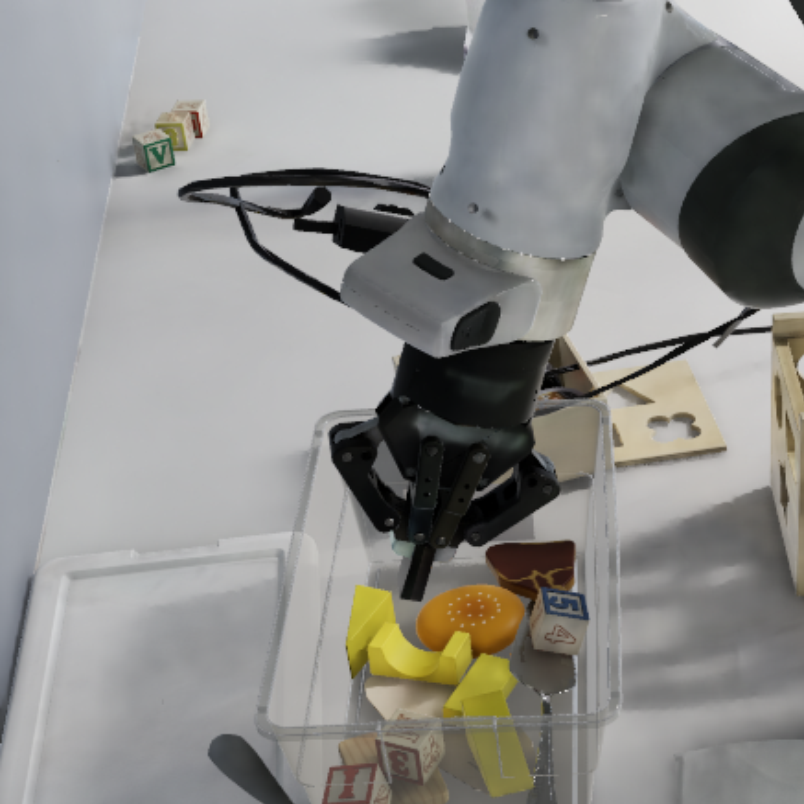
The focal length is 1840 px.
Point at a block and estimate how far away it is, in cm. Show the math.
Location: (562, 611)
Opposite edges: (554, 653), (564, 590)
Span in pixels = √((564 - 554)² + (653 - 590)²) = 64 px
Physical span ≈ 4.1 cm
Distance from the camera = focal length × physical span / span in pixels = 1840 × 4.1 / 64 = 117.9 cm
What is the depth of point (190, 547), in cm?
132.8
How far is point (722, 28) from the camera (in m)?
2.09
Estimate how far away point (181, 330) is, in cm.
158.7
